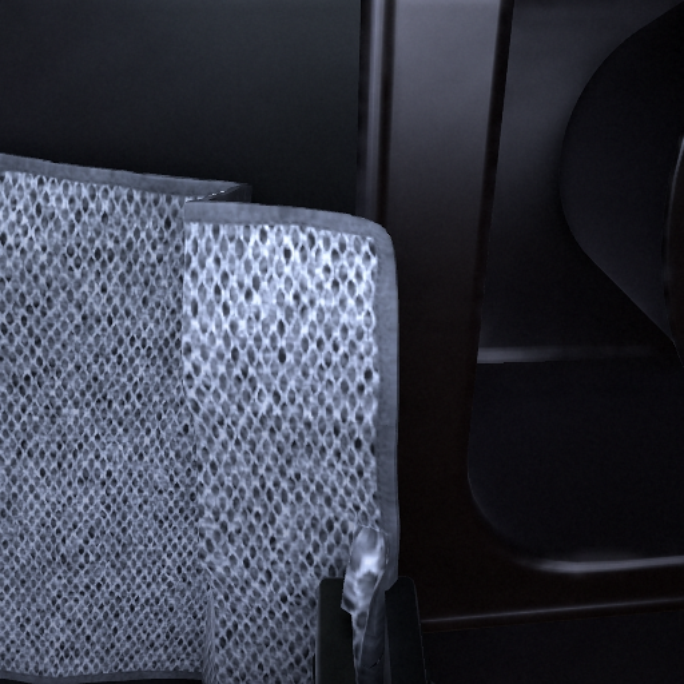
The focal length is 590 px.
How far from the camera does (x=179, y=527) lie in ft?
0.648

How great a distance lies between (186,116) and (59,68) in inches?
1.27

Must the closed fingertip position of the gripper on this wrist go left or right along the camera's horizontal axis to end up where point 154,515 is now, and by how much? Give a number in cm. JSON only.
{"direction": "left", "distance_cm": 6.7}

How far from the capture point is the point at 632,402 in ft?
1.170

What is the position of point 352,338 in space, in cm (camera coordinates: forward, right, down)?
(12.6, 0.2, -0.1)

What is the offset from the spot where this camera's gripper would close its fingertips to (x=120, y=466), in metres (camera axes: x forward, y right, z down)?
(0.049, -0.075, -0.024)

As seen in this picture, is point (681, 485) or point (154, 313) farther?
point (681, 485)

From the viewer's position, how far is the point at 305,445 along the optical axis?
13.1cm

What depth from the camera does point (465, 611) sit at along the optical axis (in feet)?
0.743

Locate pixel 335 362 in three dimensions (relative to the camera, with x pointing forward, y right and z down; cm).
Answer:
(12.7, -0.1, 0.4)

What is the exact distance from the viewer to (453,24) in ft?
0.511

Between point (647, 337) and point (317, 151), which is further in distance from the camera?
point (647, 337)

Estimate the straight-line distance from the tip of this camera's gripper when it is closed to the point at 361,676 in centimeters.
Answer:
1.5

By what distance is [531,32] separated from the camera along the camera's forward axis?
12.88 inches

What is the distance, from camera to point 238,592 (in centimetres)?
14.8

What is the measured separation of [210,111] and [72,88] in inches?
1.36

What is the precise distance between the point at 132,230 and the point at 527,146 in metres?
0.265

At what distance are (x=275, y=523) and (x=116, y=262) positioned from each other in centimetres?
8.2

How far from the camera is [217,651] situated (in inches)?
6.21

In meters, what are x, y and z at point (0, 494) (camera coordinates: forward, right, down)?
(0.182, -0.105, 0.047)

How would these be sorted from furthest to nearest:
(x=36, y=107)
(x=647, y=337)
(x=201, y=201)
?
(x=647, y=337) → (x=36, y=107) → (x=201, y=201)

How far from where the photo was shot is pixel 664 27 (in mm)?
265

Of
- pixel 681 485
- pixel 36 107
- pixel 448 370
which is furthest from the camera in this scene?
pixel 681 485

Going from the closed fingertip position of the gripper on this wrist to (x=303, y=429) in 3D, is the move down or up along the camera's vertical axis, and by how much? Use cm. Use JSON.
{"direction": "up", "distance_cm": 4.4}

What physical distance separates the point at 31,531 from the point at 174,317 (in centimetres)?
8.6

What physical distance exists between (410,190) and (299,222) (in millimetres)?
57

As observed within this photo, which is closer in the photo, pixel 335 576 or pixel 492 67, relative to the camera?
pixel 335 576
